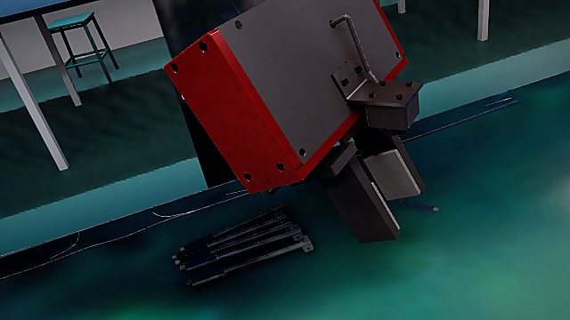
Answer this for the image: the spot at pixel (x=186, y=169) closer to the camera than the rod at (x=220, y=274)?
no
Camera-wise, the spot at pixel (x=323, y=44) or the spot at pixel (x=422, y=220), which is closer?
spot at pixel (x=323, y=44)
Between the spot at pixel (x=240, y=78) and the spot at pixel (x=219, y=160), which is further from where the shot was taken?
spot at pixel (x=219, y=160)
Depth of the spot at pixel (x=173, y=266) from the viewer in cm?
35.7
